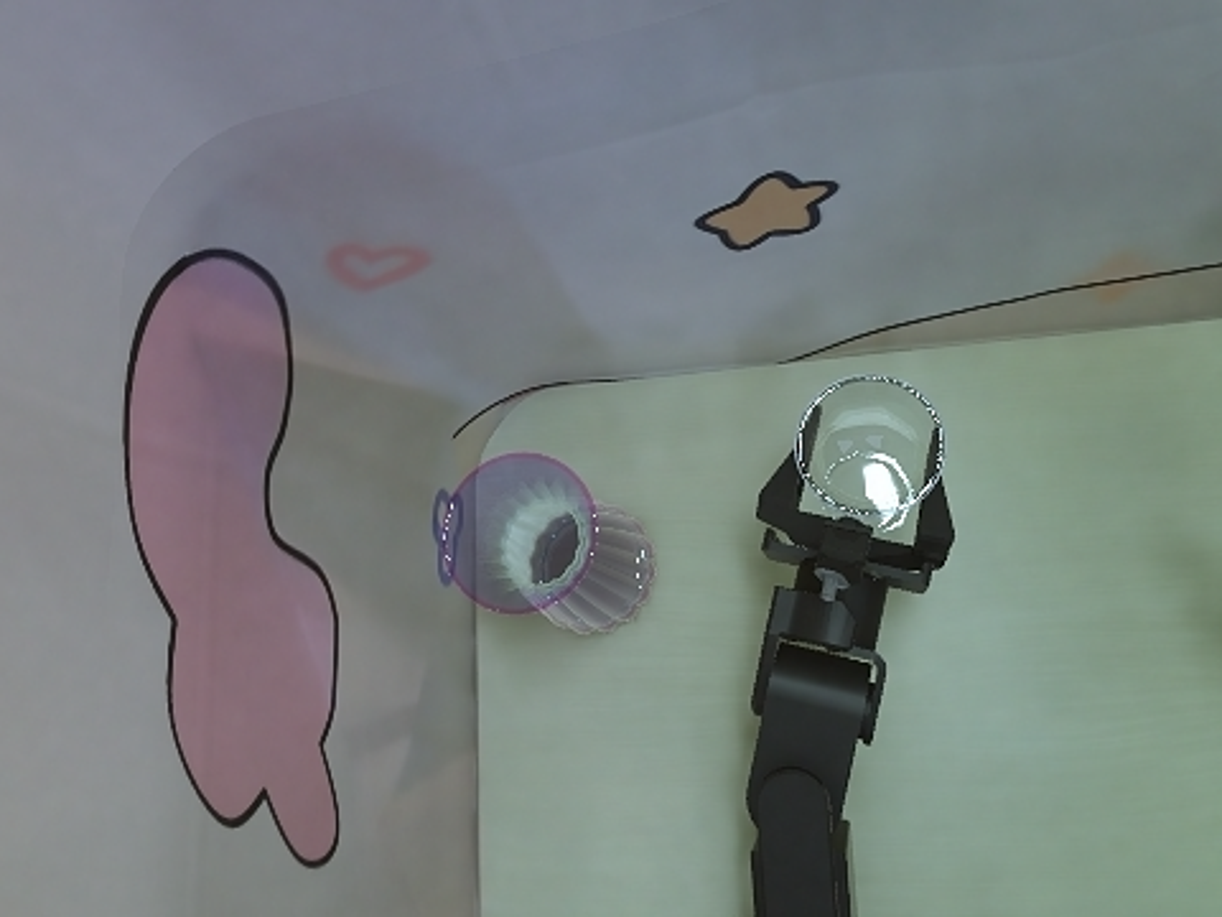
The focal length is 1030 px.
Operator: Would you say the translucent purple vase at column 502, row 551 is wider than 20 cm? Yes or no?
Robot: No
